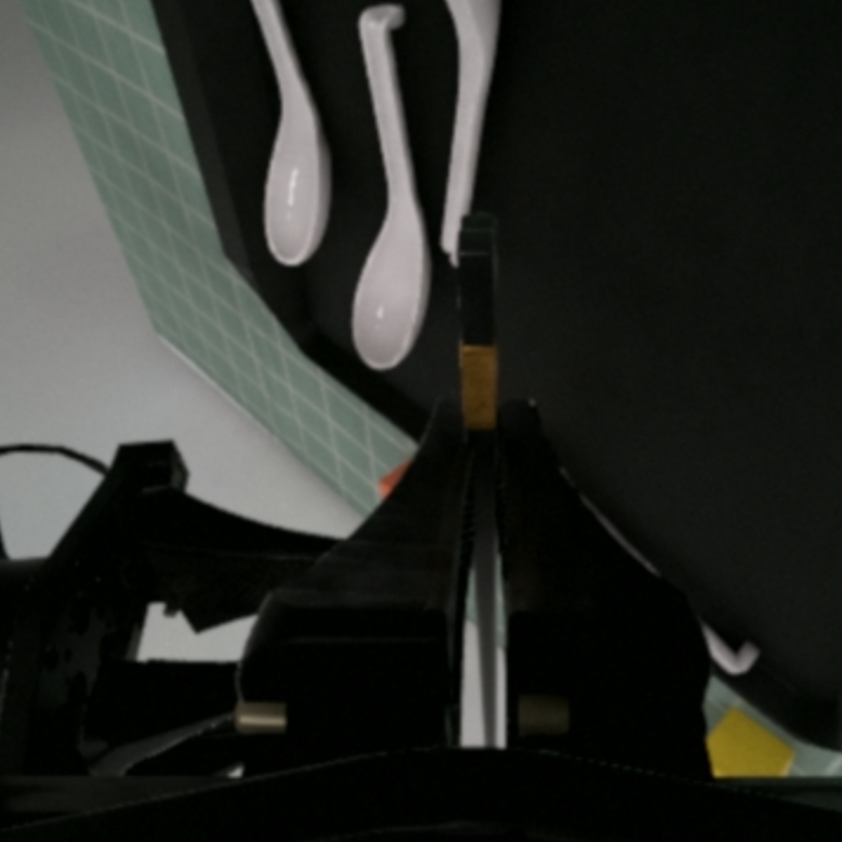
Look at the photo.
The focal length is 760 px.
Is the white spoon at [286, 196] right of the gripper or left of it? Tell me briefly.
Left.

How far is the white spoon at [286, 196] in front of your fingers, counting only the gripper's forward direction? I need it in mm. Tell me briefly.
Close to 240 millimetres.

